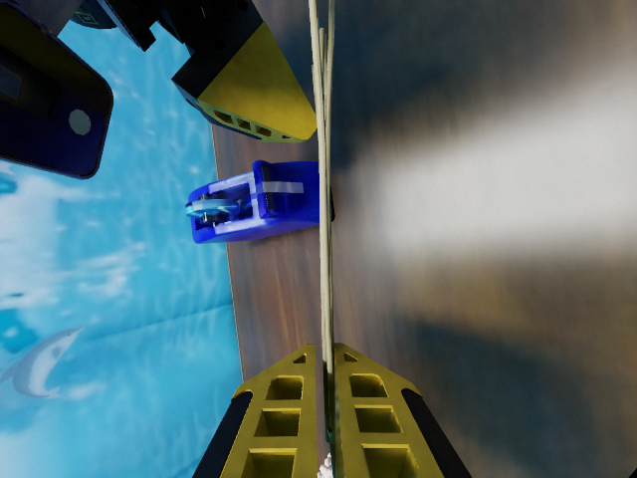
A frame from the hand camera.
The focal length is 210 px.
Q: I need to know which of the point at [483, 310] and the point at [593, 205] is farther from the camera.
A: the point at [483, 310]
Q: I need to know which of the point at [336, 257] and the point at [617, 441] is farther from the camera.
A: the point at [336, 257]
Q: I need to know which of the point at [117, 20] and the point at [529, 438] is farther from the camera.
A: the point at [529, 438]
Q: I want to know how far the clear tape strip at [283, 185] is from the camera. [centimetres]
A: about 14.8 cm
